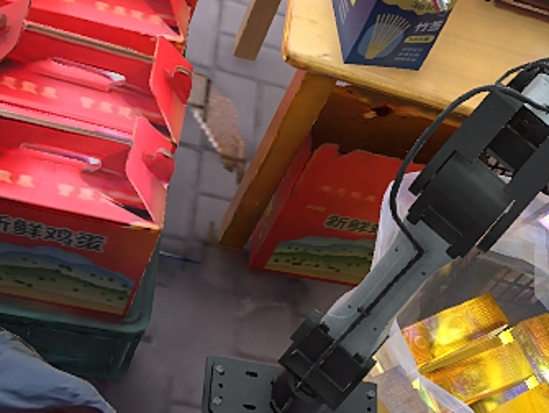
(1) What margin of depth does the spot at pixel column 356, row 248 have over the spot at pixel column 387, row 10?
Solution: 1.5 feet
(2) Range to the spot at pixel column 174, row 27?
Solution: 4.6 feet
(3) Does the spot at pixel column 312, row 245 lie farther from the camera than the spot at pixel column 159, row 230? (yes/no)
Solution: Yes
